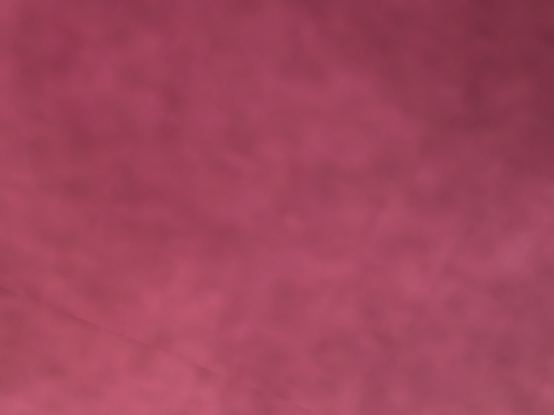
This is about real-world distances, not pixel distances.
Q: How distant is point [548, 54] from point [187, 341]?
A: Going straight from point [187, 341] to point [548, 54] covers 42 mm.
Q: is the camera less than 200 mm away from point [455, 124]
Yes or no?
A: Yes
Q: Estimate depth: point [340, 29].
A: Point [340, 29] sits 106 mm from the camera.
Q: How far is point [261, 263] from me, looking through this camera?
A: The camera depth at point [261, 263] is 113 mm.
